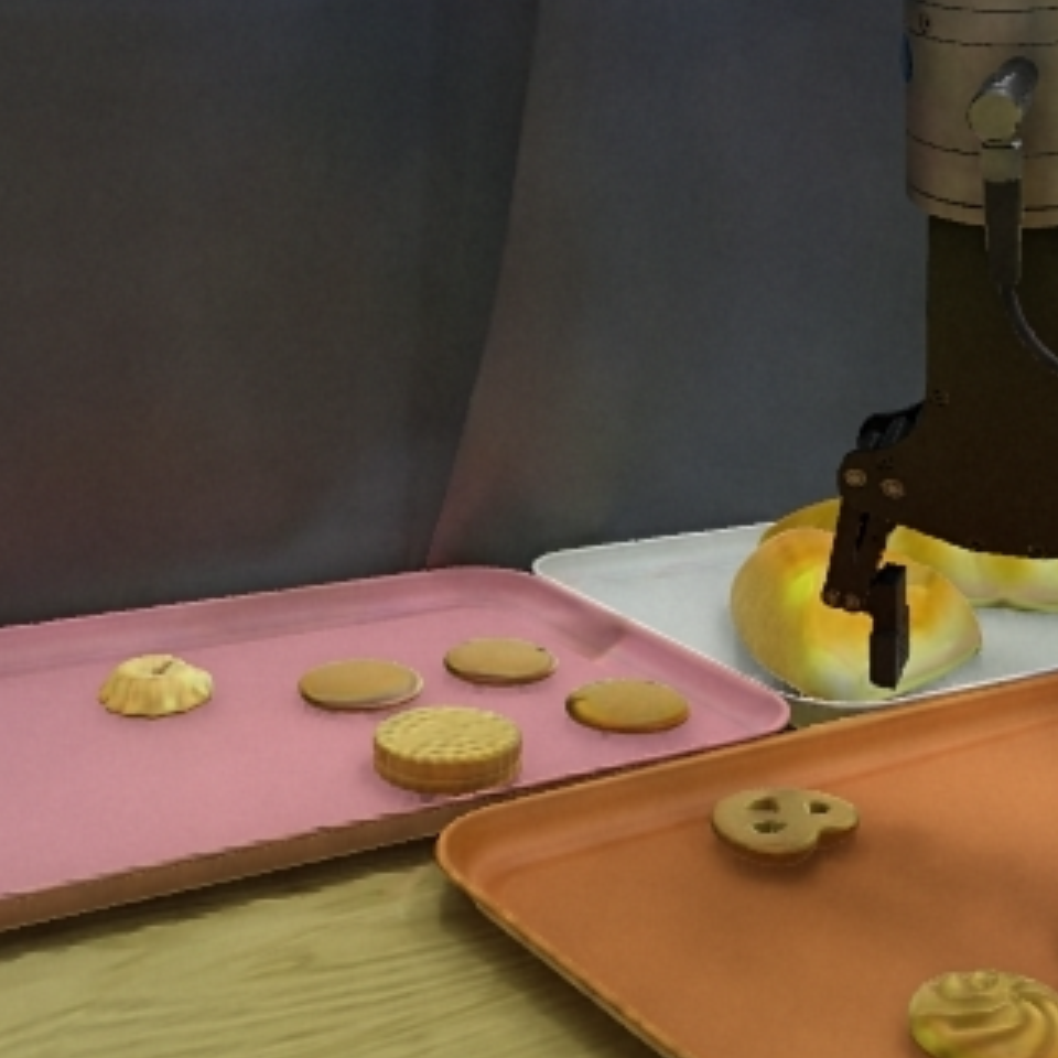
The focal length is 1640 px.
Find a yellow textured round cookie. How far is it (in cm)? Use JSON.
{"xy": [457, 752], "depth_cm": 51.0}
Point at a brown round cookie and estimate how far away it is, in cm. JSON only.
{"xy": [510, 652], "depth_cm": 61.7}
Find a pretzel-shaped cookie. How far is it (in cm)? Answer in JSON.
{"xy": [765, 831], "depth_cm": 47.5}
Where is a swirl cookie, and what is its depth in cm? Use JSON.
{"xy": [1016, 1013], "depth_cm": 36.9}
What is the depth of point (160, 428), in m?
0.647
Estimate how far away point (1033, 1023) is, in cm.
36.4
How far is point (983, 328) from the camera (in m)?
0.411
